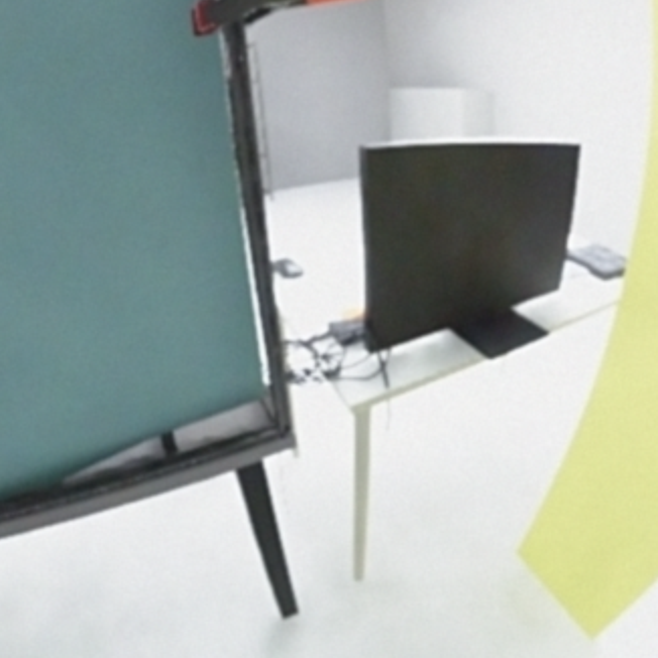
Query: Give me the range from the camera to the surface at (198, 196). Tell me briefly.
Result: 0.44 m or so.
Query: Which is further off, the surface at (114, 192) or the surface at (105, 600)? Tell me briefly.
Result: the surface at (105, 600)
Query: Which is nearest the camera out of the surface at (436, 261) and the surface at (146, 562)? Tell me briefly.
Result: The surface at (436, 261) is the nearer one.
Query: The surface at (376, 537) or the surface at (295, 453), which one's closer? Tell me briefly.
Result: The surface at (376, 537) sits closer.
